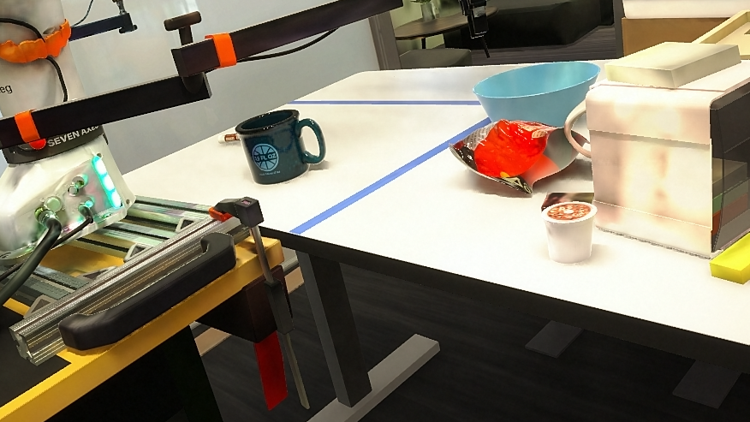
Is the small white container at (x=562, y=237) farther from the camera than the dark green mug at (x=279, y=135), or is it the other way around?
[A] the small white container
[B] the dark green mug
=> B
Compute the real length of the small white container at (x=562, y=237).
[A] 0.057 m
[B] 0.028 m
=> A
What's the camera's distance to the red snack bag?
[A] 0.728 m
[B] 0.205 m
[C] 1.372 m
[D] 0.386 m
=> A
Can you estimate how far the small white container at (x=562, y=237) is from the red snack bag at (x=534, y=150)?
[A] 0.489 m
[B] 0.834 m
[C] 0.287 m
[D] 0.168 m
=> D
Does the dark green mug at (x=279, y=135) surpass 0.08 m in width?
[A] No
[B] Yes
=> B
